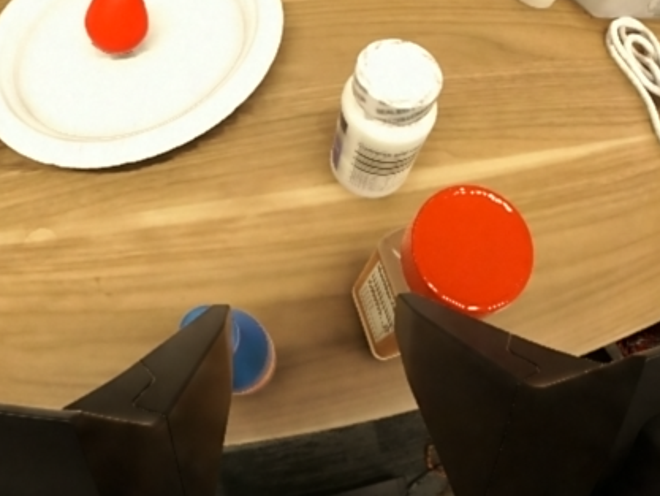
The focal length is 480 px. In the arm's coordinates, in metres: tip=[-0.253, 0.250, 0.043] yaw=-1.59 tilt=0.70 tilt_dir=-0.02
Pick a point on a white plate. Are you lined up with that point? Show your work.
White plate: pixel (128, 102)
Where the gripper would land if lowered vertically: (294, 366)
Gap right in the picture ≈ -0.094 m
Gap up in the picture ≈ 0.162 m
Picture right, in the arm's axes = (cos(yaw), sin(yaw)) = (cos(-1.59), sin(-1.59)) = (-0.019, -1.000)
Picture up, in the arm's axes = (-sin(yaw), cos(yaw)) = (1.000, -0.019)
Move = gap right × picture right + gap up × picture up = -0.094 × (-0.019, -1.000) + 0.162 × (1.000, -0.019) = (0.164, 0.091) m
New position = tip + move = (-0.253, 0.250) + (0.164, 0.091) = (-0.089, 0.341) m
Distance to move = √(0.164² + 0.091²) = 0.188 m
Lined up (within 0.02 m)? 0.188 ≥ 0.02, so no
